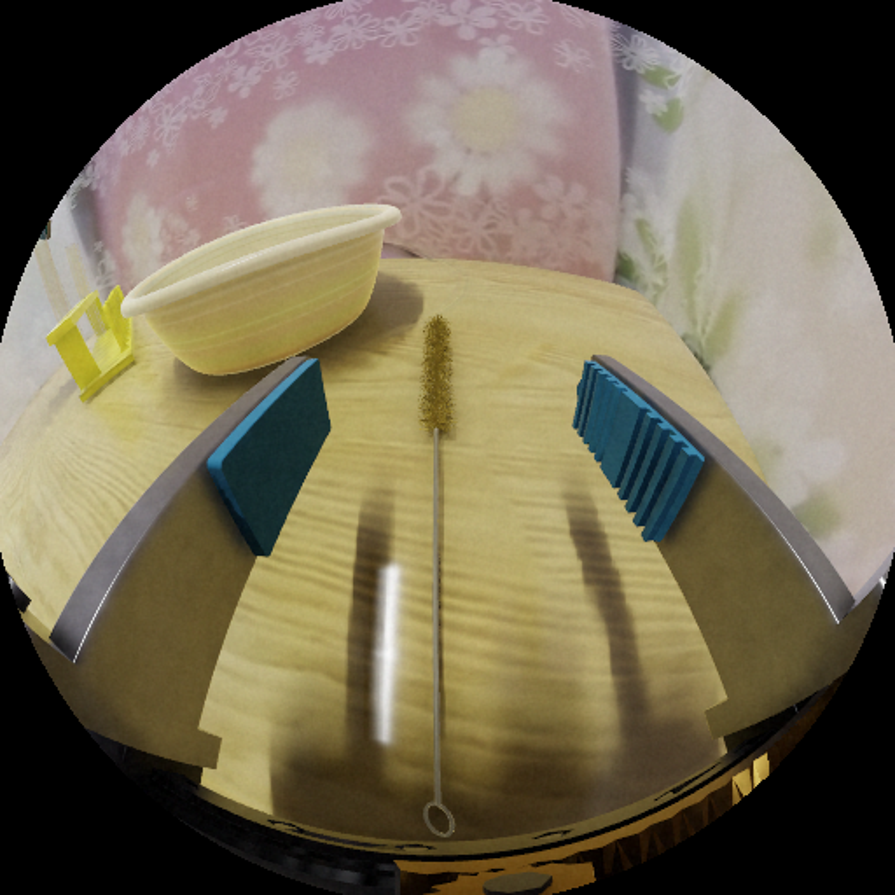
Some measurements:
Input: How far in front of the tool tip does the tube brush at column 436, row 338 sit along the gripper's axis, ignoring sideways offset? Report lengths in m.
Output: 0.119
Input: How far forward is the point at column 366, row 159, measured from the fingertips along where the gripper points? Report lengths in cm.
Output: 32.8
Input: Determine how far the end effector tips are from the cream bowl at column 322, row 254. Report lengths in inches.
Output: 5.0
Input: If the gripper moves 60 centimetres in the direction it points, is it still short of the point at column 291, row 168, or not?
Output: nope
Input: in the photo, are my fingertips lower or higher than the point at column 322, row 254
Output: lower
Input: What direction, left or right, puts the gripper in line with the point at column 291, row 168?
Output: left
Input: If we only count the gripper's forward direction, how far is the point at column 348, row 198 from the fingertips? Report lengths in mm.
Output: 338
